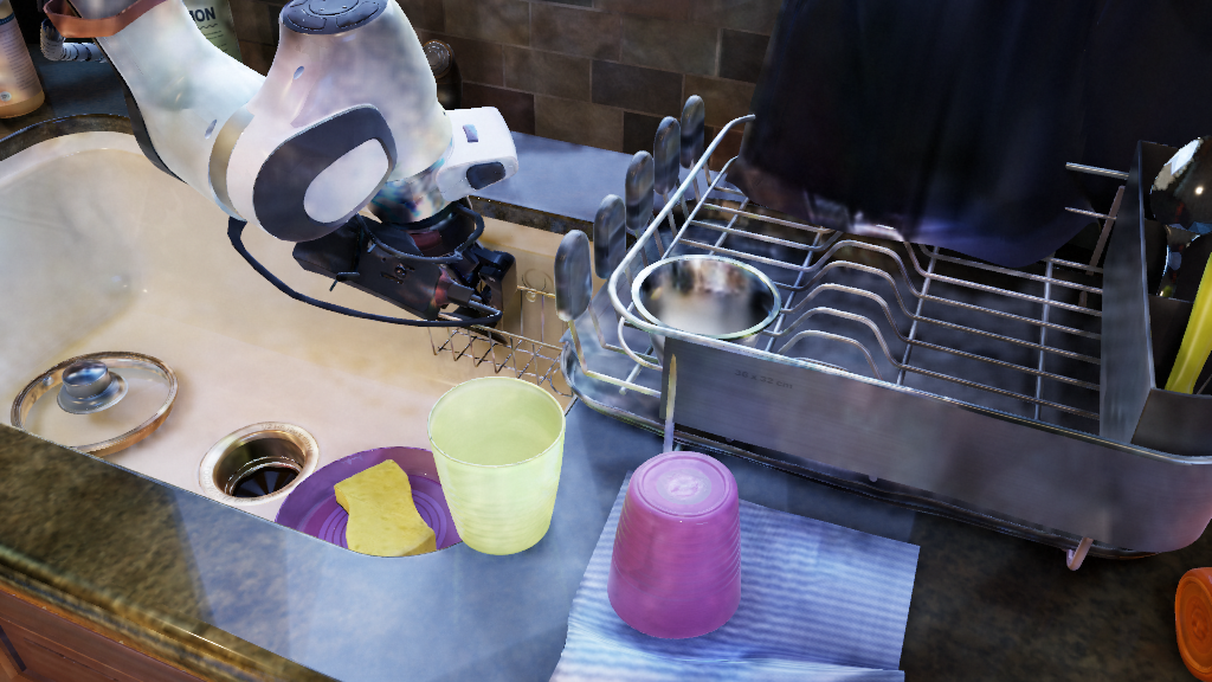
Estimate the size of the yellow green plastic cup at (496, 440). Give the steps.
Real span ~ 10.5 cm
Endpoints: (496, 376), (496, 555)
Apparent span = 555 - 376 = 179 px
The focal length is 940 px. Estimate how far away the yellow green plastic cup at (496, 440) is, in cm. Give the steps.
Distance from the camera = focal length * real span / apparent span = 940 * 10.5 / 179 = 55.1 cm
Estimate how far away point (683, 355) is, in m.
0.553
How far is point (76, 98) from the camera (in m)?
1.077
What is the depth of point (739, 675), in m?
0.467
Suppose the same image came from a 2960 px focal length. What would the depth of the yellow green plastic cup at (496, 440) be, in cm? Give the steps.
Distance from the camera = focal length * real span / apparent span = 2960 * 10.5 / 179 = 173.6 cm
